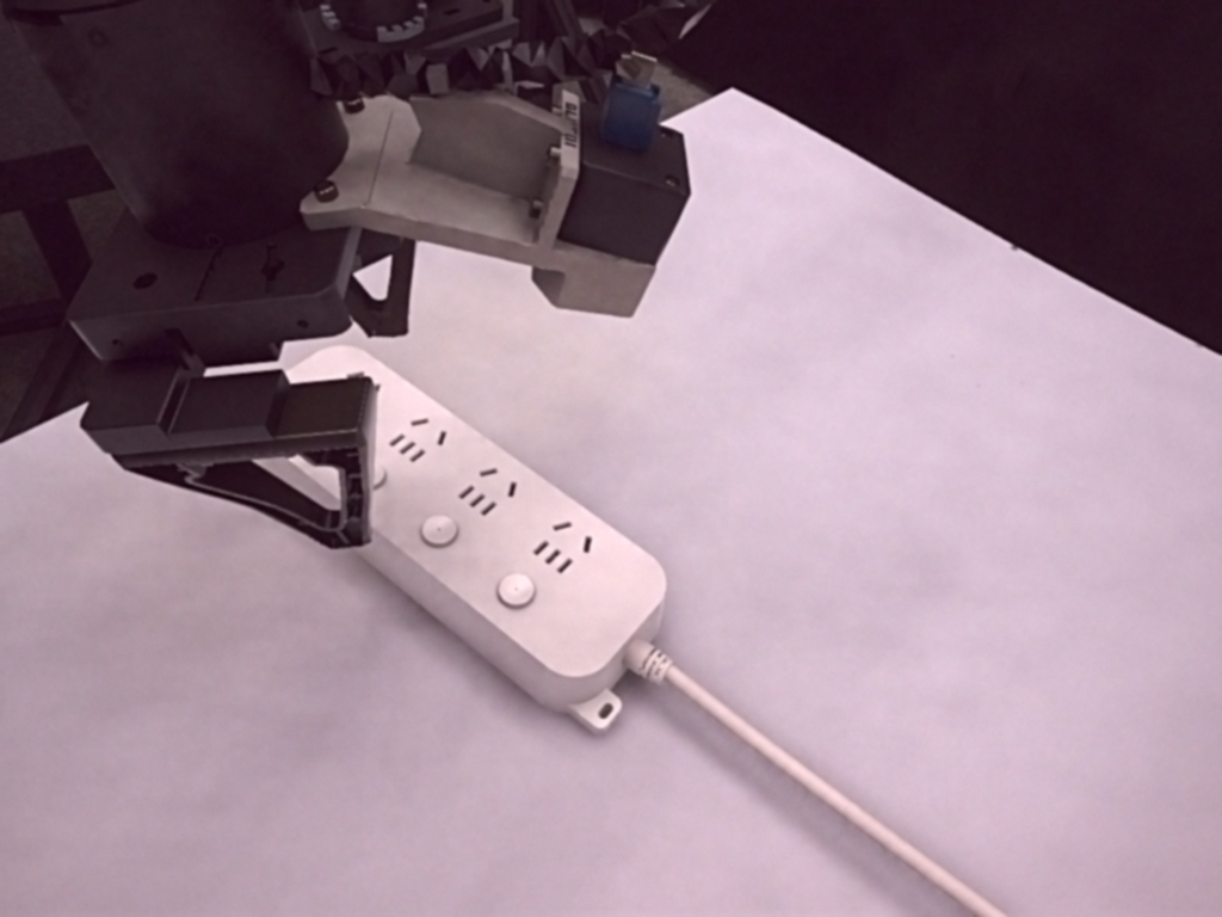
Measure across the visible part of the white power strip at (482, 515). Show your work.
Real size ≈ 7.4 cm
Edges: (419, 604), (521, 462)
Size in the image = √((521 - 419)² + (604 - 462)²) = 175 px
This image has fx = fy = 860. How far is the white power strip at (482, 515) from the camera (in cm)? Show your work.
Depth = focal length × real size / size in the image = 860 × 7.4 / 175 = 36.4 cm
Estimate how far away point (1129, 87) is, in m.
1.354
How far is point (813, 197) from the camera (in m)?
0.598
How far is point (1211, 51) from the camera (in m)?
1.268
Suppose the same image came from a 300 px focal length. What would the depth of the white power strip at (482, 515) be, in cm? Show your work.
Depth = focal length × real size / size in the image = 300 × 7.4 / 175 = 12.7 cm
